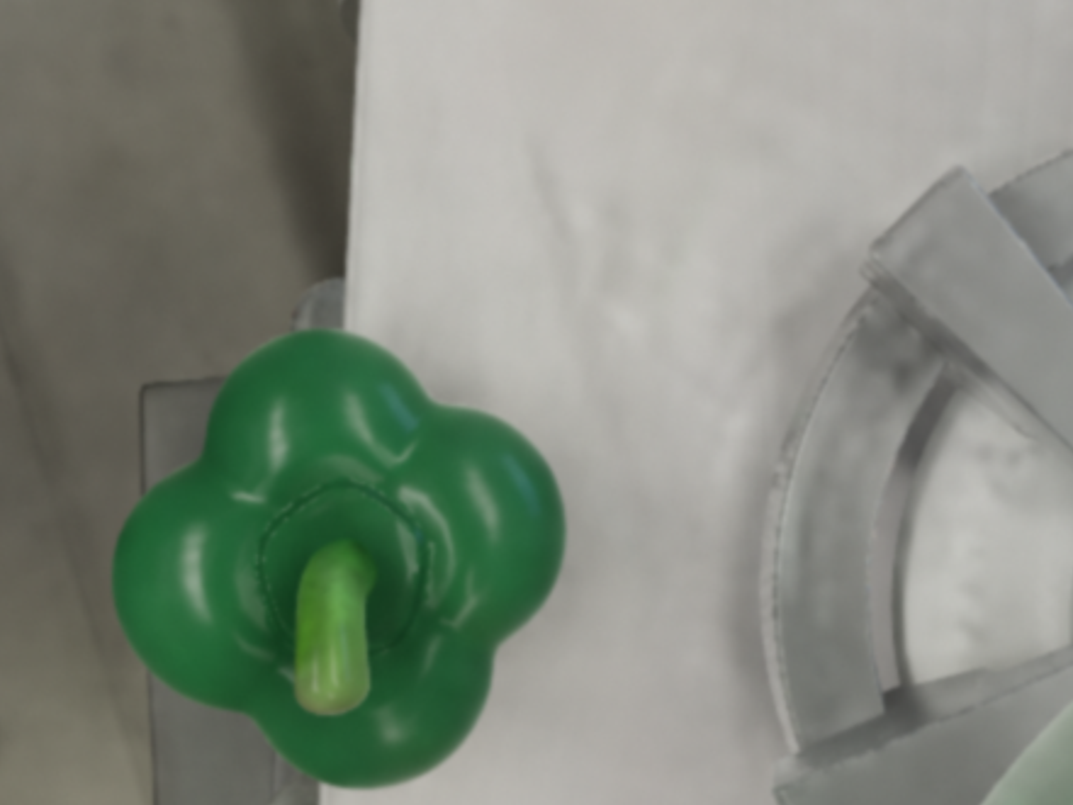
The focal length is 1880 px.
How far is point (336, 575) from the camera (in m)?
0.191
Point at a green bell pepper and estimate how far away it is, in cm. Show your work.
Position in the image: (383, 616)
Edge pixels: (243, 714), (441, 401)
Span in the image = sqrt((441 - 243)**2 + (714 - 401)**2) = 370 px
Physical span ~ 4.0 cm
Depth = focal length * physical span / span in the image = 1880 * 4.0 / 370 = 20.3 cm
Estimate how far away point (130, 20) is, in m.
1.096
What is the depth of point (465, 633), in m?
0.205
